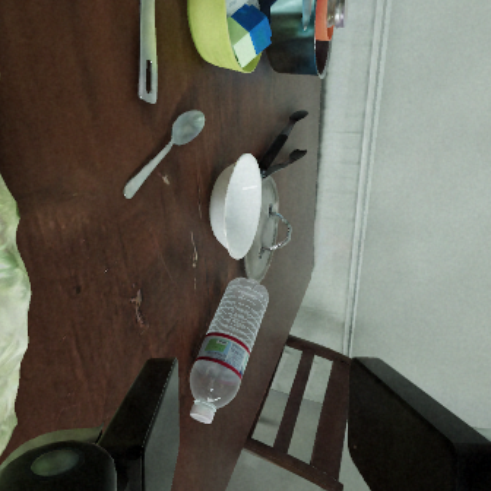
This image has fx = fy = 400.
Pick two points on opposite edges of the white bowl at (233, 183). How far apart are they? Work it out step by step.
True size ≈ 12.1 cm
Edge pixels: (229, 253), (241, 154)
Apparent size = sqrt((241 - 229)^2 + (253 - 154)^2) = 100 px
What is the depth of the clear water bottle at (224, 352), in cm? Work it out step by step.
True size ≈ 17.9 cm
Edge pixels: (204, 405), (253, 279)
Apparent size = sqrt((253 - 204)^2 + (405 - 279)^2) = 135 px
Distance from the camera = focal length * true size / apparent size = 400 * 17.9 / 135 = 53.0 cm
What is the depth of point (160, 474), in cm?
6.1
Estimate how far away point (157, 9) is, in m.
0.34
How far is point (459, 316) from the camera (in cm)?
120.0
